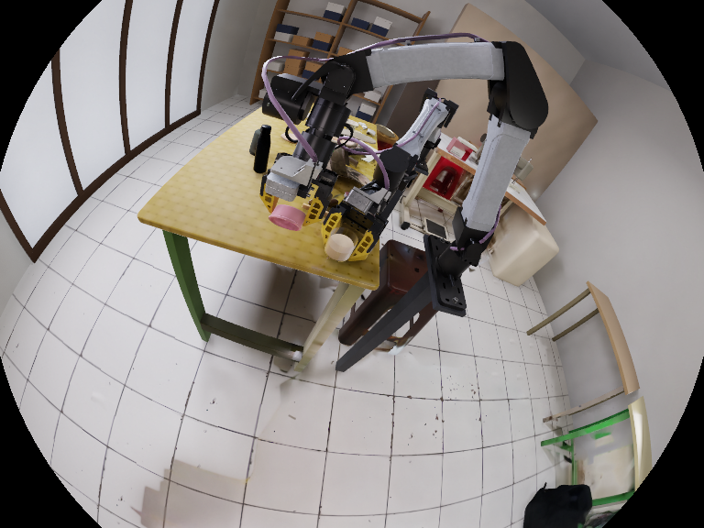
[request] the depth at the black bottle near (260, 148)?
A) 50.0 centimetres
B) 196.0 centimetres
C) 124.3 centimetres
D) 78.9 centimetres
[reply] A)
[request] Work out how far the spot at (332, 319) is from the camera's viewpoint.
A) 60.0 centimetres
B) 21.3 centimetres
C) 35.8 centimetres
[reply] A)
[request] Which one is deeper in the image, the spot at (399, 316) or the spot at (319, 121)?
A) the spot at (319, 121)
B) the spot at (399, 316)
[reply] B)
